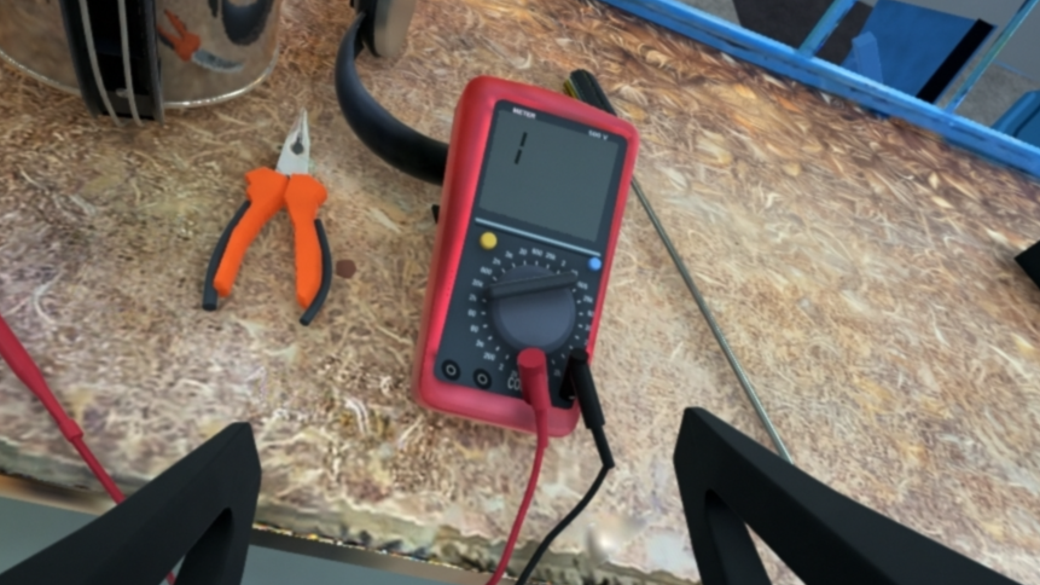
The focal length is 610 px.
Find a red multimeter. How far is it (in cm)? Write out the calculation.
Pixel: (535, 274)
Opposite edges: (481, 422), (554, 90)
Size in the image = √((554 - 481)² + (422 - 90)²) = 340 px
Real size ≈ 16.9 cm
Depth = focal length · real size / size in the image = 610 · 16.9 / 340 = 30.3 cm
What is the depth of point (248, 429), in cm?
10.9
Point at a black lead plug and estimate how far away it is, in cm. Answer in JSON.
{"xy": [570, 387], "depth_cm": 27.9}
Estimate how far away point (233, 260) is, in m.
0.304
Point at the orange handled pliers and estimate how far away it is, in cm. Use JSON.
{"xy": [304, 200], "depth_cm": 34.3}
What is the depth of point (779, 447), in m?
0.356
